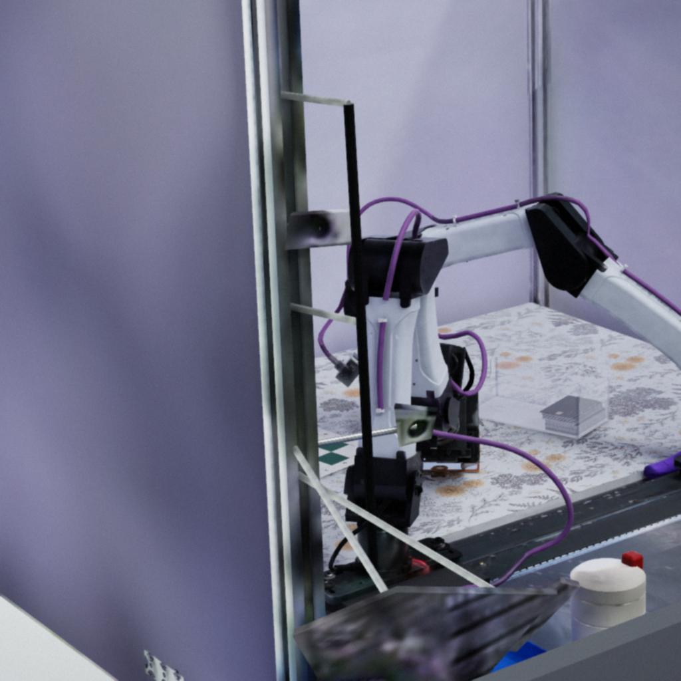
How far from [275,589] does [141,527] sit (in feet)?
1.004

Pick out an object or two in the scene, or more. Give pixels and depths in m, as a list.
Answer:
- clear plastic box [559, 400]: 3.050 m

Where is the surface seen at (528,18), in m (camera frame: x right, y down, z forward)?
(0.315, -0.539, 3.540)

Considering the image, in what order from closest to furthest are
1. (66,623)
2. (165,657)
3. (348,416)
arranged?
(165,657), (66,623), (348,416)

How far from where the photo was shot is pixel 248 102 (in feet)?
6.539

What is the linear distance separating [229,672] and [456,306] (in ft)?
4.621

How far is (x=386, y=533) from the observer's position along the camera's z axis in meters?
2.541

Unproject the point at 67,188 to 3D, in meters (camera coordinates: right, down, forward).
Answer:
(-0.307, -0.171, 2.379)

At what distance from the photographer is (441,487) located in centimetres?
289.9

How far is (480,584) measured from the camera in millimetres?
1837

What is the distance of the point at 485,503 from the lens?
2838 millimetres

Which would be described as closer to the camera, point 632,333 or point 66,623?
point 66,623

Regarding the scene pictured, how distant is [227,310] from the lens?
7.018ft

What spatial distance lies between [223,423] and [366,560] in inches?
16.55

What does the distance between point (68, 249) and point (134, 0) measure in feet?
1.182

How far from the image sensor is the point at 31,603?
106.87 inches

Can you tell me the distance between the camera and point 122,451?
7.886ft

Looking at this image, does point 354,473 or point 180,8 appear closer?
point 180,8
